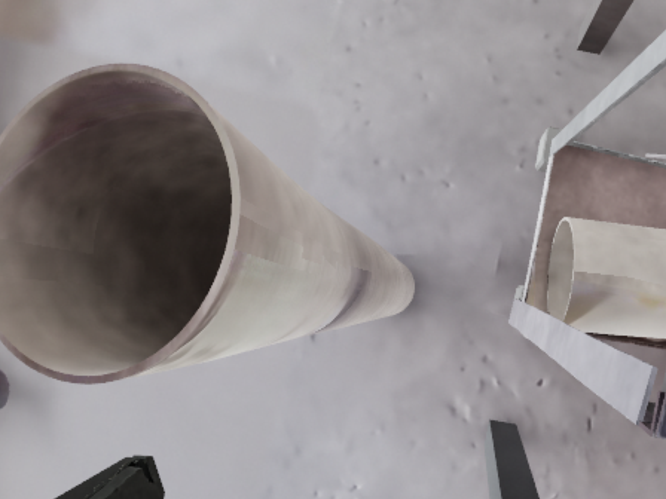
Estimate depth: the large beige pipe seen at column 131, row 276. Report lengths in cm. No need to be exact. 33
Estimate depth: the spot at column 541, row 254. Report lengths in cm. No need to be exact. 108
Estimate depth: the spot at column 104, row 281. Report lengths in cm. No need to be exact. 30
Estimate depth: the spot at column 58, row 296. Report lengths in cm. No need to be exact. 25
Estimate depth: the spot at column 617, row 401. Report lengths in cm. No need to be exact. 47
Estimate depth: the spot at column 116, row 195. Report lengths in cm. No need to be exact. 30
